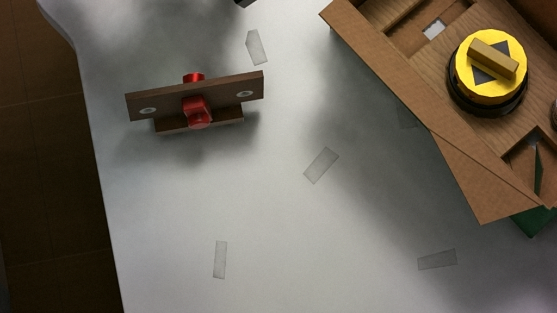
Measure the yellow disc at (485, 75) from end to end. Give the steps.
True size ≈ 5.9 cm
Endpoints: (475, 102), (503, 31)
Size in pixels = √((503 - 475)² + (102 - 31)²) = 76 px
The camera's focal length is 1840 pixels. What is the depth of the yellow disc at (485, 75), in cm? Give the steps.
Depth = focal length × true size / size in pixels = 1840 × 5.9 / 76 = 142.8 cm
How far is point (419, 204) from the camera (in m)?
1.444
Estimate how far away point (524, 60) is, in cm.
142.1
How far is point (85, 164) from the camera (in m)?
2.228
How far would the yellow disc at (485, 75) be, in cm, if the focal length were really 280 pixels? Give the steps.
Depth = focal length × true size / size in pixels = 280 × 5.9 / 76 = 21.7 cm
